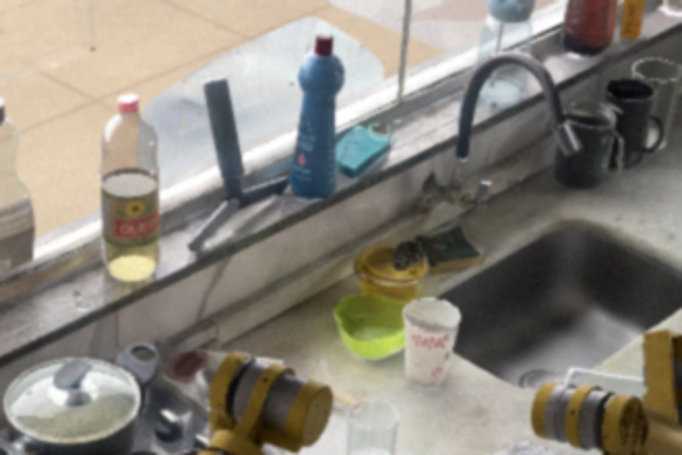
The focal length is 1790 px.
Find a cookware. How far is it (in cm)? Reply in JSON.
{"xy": [87, 414], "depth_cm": 219.6}
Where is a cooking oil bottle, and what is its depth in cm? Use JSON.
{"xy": [122, 149], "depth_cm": 233.1}
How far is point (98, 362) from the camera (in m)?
2.301
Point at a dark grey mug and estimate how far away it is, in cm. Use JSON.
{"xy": [596, 123], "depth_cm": 298.9}
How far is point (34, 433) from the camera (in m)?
2.190
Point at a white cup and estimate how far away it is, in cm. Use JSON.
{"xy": [426, 325], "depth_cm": 252.3}
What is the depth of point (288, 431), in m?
1.680
